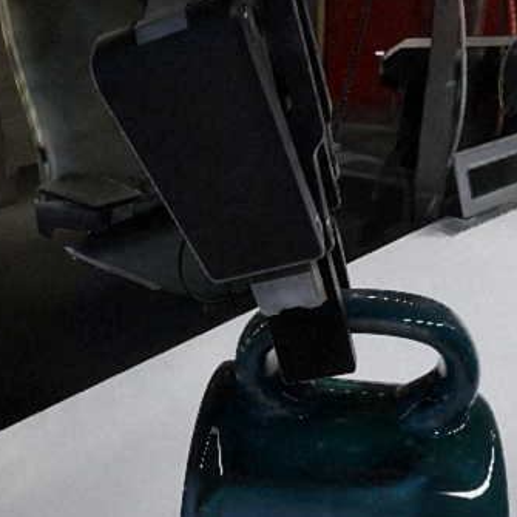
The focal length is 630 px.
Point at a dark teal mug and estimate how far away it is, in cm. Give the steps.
Position in the image: (371, 483)
Opposite edges: (187, 466), (509, 495)
Size in pixels = sqrt((509 - 187)^2 + (495 - 466)^2) = 323 px
True size ≈ 9.0 cm
Depth = focal length * true size / size in pixels = 630 * 9.0 / 323 = 17.6 cm
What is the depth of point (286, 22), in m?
0.139
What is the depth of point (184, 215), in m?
0.128
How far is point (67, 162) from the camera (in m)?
1.344
